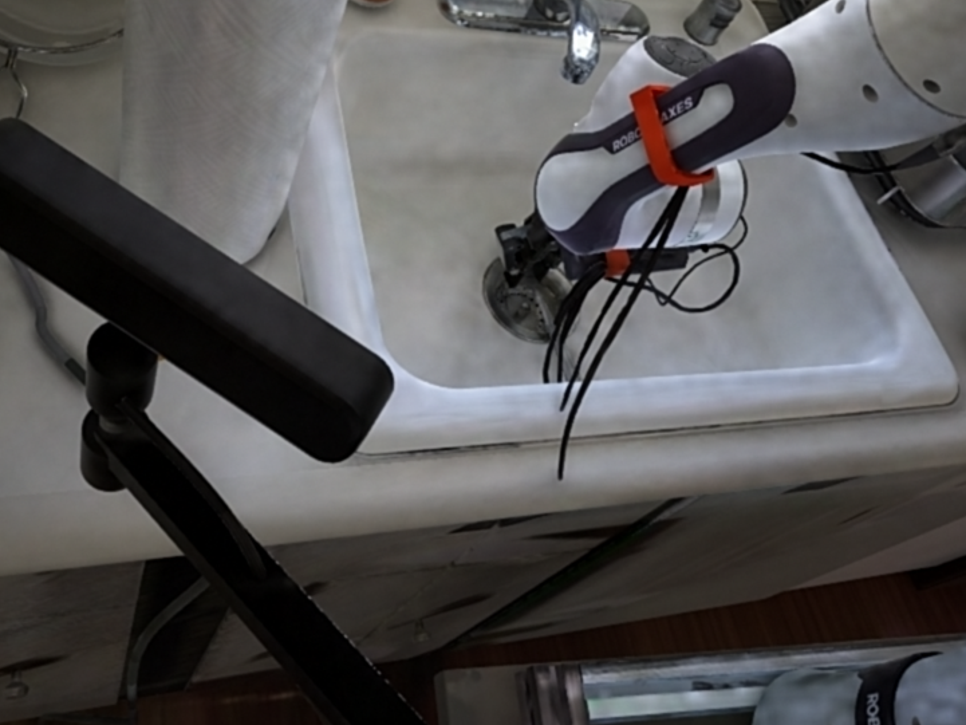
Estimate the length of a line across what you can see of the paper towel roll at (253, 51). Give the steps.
Real size: about 12.7 cm
Endpoints: (124, 12), (324, 73)
Size in pixels = sqrt((324 - 124)^2 + (73 - 12)^2) = 209 px
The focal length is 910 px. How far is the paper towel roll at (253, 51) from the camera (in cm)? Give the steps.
Depth = focal length * real size / size in pixels = 910 * 12.7 / 209 = 55.3 cm
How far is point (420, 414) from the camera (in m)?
0.674
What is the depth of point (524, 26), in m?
0.966
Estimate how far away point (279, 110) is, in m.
0.578
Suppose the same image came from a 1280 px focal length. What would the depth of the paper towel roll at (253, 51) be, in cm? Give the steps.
Depth = focal length * real size / size in pixels = 1280 * 12.7 / 209 = 77.8 cm
